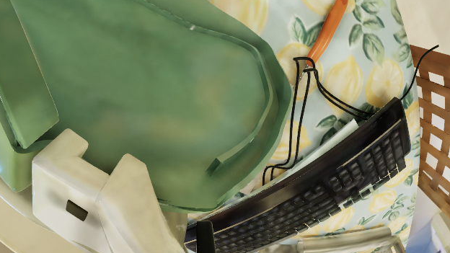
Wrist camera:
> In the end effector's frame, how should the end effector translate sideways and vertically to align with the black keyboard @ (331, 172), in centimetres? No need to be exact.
20 to the right / 8 down
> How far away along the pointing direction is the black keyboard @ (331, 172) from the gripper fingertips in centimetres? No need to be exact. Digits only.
18
